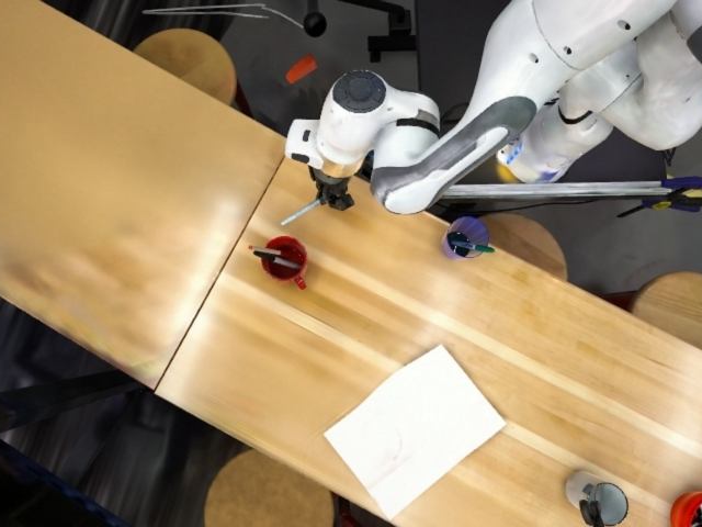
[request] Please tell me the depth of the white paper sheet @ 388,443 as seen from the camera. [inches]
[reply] 40.3
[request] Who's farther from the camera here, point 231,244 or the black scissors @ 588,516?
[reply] point 231,244
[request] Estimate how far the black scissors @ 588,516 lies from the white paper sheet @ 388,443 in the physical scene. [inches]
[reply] 14.1
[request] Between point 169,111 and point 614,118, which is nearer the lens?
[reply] point 614,118
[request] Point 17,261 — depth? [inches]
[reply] 40.8
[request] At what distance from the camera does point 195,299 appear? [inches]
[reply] 41.2
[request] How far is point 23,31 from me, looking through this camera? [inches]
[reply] 43.8
